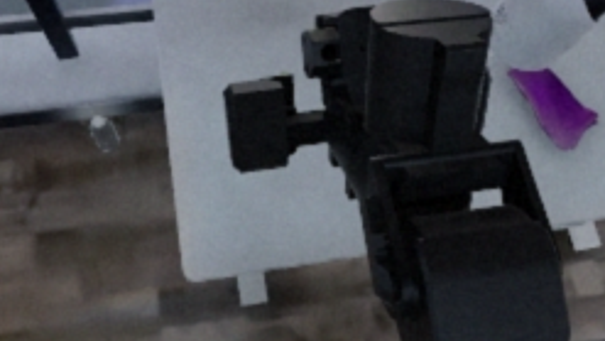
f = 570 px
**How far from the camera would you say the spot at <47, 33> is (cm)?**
140.6

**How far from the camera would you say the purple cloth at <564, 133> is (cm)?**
88.1

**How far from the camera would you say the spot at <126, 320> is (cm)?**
146.4

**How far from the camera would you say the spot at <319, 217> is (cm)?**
81.4

